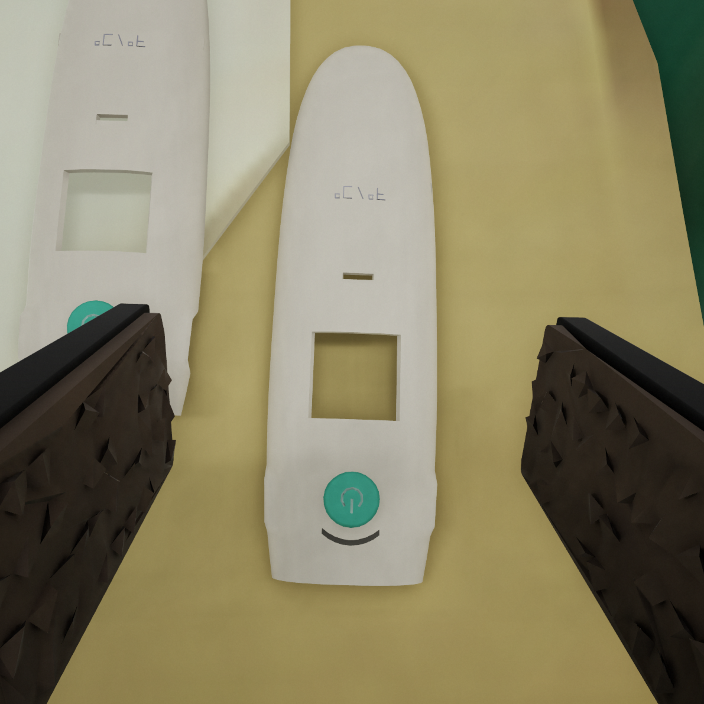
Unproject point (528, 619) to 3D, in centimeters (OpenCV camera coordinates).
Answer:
(4.0, 6.0, 12.0)

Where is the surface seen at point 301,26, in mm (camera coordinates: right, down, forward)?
(-14, -89, 147)

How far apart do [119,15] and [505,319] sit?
120mm

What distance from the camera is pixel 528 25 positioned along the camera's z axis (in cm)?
14.9

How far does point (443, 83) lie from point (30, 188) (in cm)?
11.0

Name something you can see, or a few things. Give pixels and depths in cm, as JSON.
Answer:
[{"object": "white thermometer shell", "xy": [337, 192], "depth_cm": 12.7}]

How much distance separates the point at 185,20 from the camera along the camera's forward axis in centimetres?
13.4

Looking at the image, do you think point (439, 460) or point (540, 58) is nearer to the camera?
point (439, 460)

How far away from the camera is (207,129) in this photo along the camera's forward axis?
13.5 centimetres

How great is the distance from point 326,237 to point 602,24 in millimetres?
101

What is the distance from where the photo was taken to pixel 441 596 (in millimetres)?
120

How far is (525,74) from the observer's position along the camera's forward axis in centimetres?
14.6

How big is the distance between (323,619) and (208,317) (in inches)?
2.97

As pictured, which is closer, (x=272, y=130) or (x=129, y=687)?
(x=129, y=687)

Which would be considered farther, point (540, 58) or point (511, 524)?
point (540, 58)

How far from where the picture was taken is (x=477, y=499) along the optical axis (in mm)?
124

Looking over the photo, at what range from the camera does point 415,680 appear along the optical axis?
0.117m

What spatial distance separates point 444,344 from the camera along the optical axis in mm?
131
